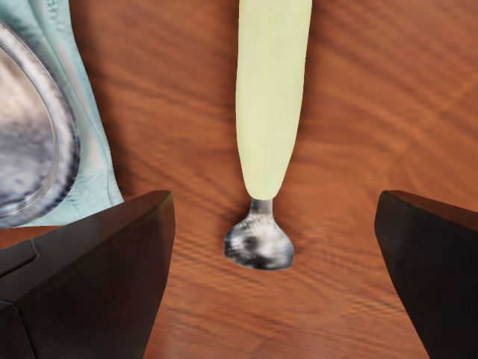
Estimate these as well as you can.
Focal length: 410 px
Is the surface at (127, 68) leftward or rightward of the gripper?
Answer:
left
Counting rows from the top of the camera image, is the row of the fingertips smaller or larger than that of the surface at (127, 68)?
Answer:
larger
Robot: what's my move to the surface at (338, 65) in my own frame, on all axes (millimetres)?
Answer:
25 millimeters to the right, 15 millimeters up, 61 millimeters forward
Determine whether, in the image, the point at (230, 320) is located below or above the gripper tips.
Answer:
below
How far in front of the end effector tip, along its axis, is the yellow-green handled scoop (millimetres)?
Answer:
47 millimeters
